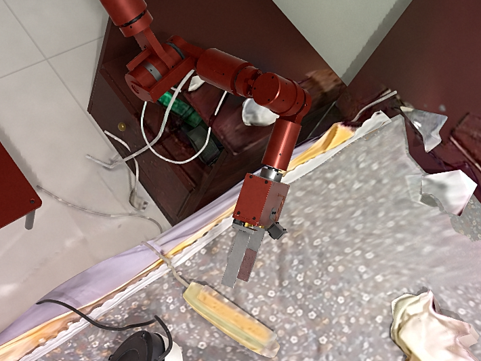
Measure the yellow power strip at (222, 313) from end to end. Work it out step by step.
Actual size ~ 19.9 cm
Opposite edges: (187, 288), (277, 352)
Size in the image = sqrt((277 - 187)**2 + (352 - 288)**2) = 110 px
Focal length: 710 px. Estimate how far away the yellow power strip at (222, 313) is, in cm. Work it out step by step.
Depth = focal length * actual size / size in the image = 710 * 19.9 / 110 = 128.4 cm
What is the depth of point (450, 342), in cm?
121.2
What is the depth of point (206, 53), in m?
1.235
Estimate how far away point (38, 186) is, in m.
1.922
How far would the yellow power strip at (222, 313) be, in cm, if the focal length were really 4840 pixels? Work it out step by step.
Depth = focal length * actual size / size in the image = 4840 * 19.9 / 110 = 875.6 cm
